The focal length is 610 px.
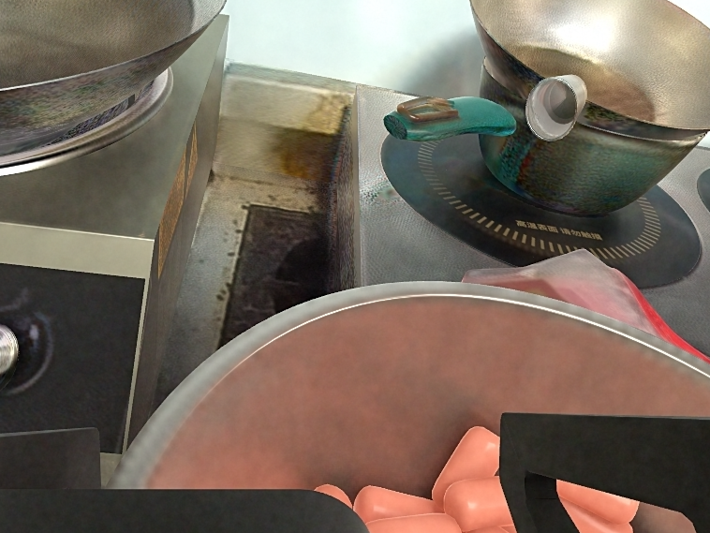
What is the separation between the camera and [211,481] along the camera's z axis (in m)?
0.20

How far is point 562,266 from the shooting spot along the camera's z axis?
385mm

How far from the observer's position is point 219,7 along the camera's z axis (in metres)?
0.45

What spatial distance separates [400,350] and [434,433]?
48mm

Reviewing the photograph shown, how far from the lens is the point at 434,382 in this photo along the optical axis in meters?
0.27

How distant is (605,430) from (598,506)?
0.20m

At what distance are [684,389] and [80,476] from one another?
0.23m

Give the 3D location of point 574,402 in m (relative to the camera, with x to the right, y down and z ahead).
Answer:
(0.093, 0.058, 0.271)

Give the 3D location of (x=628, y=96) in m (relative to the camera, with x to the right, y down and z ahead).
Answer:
(0.256, -0.161, 0.582)

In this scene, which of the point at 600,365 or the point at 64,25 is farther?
the point at 64,25

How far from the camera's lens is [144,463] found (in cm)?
16.3

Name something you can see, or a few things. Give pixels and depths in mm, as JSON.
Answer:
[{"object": "green cooking pot", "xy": [596, 181], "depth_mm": 492}]

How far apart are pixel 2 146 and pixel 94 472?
1.224 ft

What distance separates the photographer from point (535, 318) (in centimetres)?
25.9

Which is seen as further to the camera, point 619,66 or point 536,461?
point 619,66

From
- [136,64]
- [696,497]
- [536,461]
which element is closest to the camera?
[696,497]

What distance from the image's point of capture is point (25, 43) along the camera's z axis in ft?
1.79

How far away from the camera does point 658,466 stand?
7.4 centimetres
